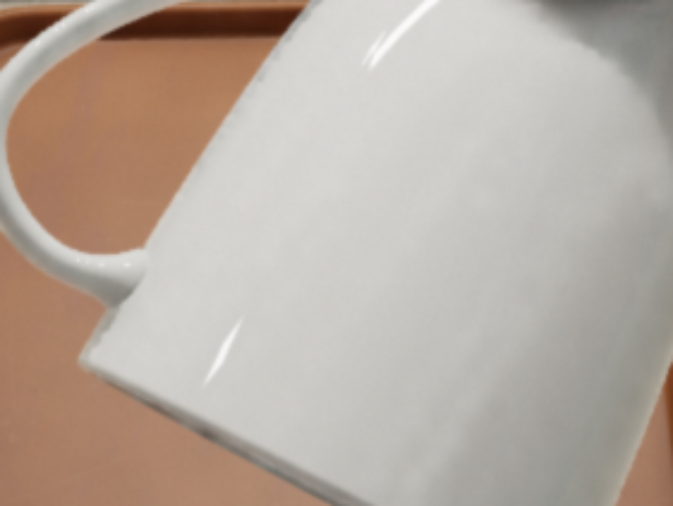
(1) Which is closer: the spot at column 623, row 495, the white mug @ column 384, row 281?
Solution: The white mug @ column 384, row 281 is in front.
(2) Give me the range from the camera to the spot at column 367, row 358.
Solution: 18.2 centimetres from the camera.
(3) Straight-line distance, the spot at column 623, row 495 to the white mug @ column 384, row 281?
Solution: That's roughly 25.9 centimetres.
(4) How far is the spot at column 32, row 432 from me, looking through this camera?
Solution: Roughly 44.6 centimetres.
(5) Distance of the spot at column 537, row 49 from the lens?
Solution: It's about 19.5 centimetres away.
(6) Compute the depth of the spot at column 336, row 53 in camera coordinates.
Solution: 20.3 centimetres or so.
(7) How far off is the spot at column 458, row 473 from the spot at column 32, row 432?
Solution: About 28.7 centimetres, straight-line.
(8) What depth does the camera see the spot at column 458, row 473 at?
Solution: The camera is 18.3 centimetres from the spot at column 458, row 473.
